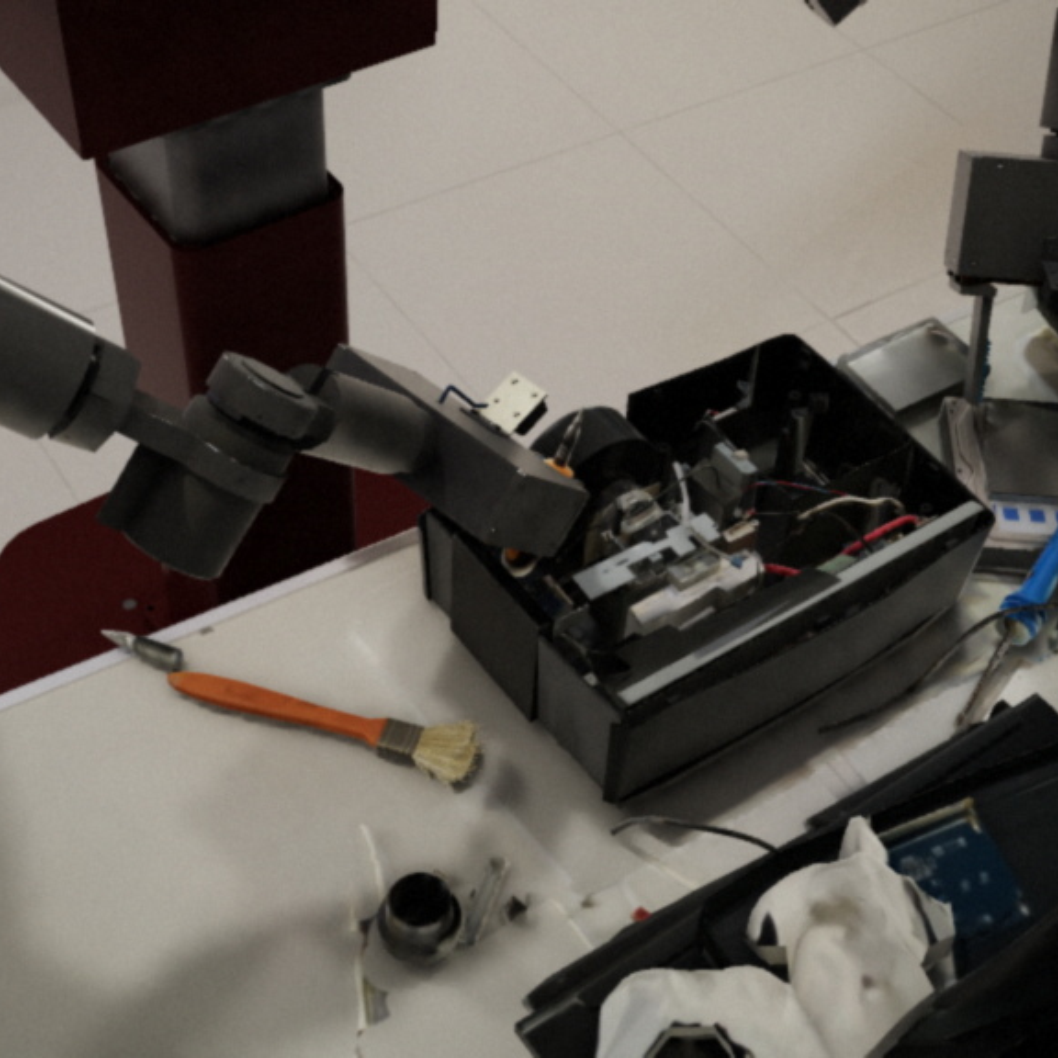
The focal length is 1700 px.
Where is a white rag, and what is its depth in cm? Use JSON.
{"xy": [869, 922], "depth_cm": 85.1}
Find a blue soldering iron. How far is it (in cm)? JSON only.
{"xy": [1035, 583], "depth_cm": 115.5}
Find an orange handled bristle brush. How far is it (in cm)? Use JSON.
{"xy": [386, 737], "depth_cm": 104.8}
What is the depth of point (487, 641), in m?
1.077
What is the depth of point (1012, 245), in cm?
118.7
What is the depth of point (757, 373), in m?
1.233
